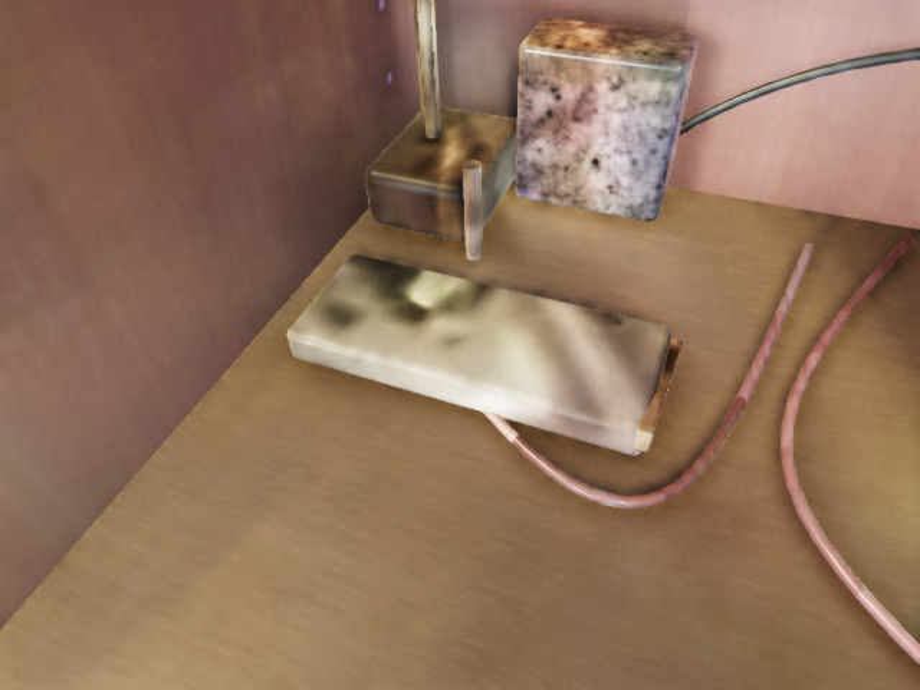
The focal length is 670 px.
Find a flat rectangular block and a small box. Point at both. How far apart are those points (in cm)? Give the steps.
Flat rectangular block: at (551, 358), depth ≈ 22.8 cm
Small box: at (594, 161), depth ≈ 29.3 cm
Gap across the image ≈ 8.9 cm
Depth gap = 29.3 - 22.8 = 6.5 cm
Straight-line distance = sqrt(gap across the image^2 + depth gap^2) = sqrt(8.9^2 + 6.5^2) = 11.0 cm
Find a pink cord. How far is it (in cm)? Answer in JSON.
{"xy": [565, 477], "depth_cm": 20.6}
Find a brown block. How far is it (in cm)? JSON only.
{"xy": [420, 187], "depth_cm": 28.4}
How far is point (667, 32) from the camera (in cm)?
27.4
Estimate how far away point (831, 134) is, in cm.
28.4
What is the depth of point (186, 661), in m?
0.17
